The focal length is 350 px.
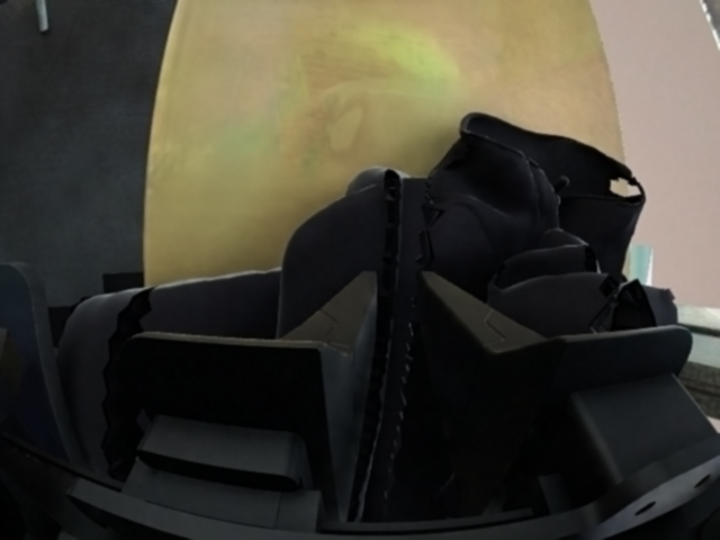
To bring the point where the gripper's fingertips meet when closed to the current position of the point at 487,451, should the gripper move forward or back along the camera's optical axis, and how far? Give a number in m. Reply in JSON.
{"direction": "back", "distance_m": 0.056}

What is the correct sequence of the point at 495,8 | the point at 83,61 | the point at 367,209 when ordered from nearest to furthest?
the point at 367,209, the point at 495,8, the point at 83,61

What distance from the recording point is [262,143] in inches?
7.77

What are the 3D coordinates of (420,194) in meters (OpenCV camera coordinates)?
(0.020, -0.026, 0.116)

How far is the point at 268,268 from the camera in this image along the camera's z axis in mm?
203

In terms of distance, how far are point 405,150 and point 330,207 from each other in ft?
0.396

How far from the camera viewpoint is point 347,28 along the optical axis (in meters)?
0.208

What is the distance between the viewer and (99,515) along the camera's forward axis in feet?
0.091

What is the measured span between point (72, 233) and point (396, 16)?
931 mm

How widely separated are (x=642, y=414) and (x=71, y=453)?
0.790 ft

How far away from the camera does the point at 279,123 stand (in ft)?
0.655

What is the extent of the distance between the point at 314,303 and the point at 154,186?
0.439ft

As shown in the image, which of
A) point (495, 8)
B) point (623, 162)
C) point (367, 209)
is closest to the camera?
point (367, 209)

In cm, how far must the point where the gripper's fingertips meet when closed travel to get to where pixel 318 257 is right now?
2.9

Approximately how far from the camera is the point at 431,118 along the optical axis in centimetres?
23.0

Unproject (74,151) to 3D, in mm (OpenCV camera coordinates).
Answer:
(-771, -321, 691)

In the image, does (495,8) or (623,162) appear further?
(623,162)

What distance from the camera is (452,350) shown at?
7.6 centimetres

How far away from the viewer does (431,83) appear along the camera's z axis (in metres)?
0.229

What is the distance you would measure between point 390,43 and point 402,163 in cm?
9.5

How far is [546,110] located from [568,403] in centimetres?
31.3

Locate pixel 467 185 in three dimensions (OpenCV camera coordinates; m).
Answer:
(0.065, -0.052, 0.202)

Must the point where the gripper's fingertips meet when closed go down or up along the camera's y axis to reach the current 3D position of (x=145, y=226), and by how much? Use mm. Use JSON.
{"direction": "up", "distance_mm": 31}

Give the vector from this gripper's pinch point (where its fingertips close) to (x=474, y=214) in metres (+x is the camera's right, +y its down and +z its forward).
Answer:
(0.054, -0.037, 0.078)

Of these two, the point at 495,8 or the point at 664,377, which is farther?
the point at 495,8

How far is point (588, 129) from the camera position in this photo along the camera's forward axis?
0.286 m

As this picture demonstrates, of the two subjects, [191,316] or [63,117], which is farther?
[63,117]
